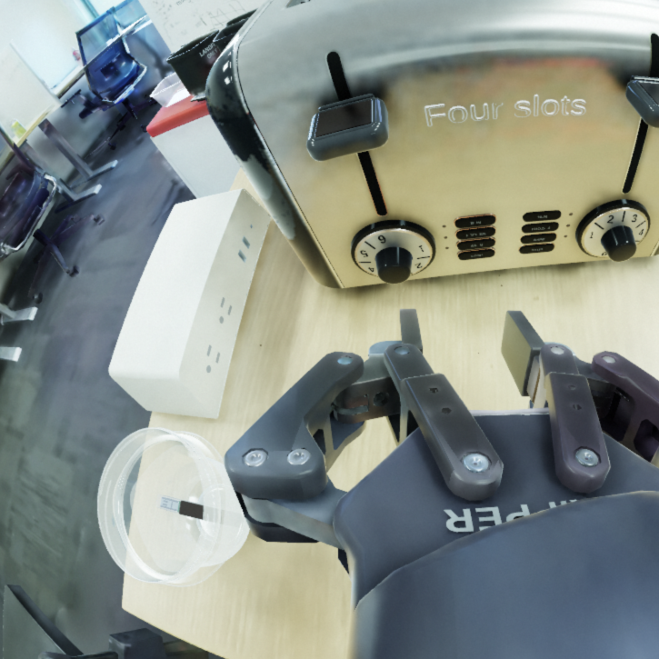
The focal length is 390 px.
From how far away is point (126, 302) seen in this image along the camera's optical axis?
1618 millimetres

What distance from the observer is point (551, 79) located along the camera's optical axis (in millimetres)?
121

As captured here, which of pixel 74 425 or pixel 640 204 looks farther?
pixel 74 425

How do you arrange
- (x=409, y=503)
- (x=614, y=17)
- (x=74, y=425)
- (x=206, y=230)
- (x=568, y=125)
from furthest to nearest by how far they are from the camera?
1. (x=74, y=425)
2. (x=206, y=230)
3. (x=568, y=125)
4. (x=614, y=17)
5. (x=409, y=503)

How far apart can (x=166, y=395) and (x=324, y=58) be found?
0.756ft

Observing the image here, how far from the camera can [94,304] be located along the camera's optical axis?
5.645 ft

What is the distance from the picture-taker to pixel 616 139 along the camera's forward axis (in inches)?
5.35

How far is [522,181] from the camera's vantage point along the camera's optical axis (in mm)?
172

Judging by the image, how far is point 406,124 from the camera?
0.15 meters

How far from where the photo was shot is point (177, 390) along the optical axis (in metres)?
0.25

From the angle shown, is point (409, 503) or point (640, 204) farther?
point (640, 204)

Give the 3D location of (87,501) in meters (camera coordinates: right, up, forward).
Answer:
(-0.951, -0.637, 1.208)

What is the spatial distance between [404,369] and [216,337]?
0.19 m

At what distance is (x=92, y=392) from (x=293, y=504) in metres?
1.71

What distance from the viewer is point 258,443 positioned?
0.09 m

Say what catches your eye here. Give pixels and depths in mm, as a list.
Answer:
- white power strip box [199, 254]: 280 mm

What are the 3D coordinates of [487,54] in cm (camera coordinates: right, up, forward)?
(5.9, 11.1, 11.9)

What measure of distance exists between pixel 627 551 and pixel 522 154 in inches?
7.06
